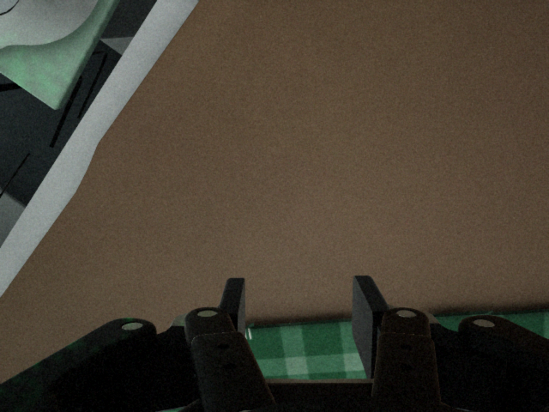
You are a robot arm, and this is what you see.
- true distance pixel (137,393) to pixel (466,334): 3.2 inches.
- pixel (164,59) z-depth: 12.6 inches.
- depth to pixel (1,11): 13.1 inches.
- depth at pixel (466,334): 5.2 inches.
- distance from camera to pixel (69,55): 18.0 inches.
